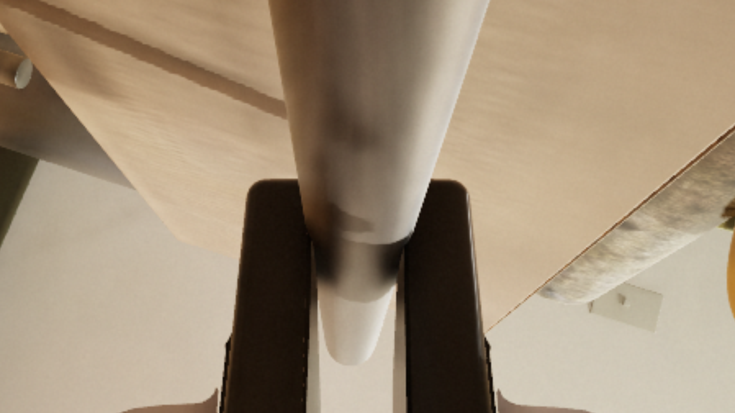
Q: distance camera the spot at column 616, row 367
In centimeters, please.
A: Roughly 149.1 cm.
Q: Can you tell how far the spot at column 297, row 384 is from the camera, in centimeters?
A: Roughly 6.9 cm.
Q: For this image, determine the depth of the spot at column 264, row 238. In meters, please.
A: Roughly 0.082 m.
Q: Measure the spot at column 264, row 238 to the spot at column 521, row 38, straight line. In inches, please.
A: Roughly 1.6 in.
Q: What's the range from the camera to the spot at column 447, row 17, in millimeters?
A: Roughly 36 mm.
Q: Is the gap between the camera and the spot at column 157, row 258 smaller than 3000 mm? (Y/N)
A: Y.
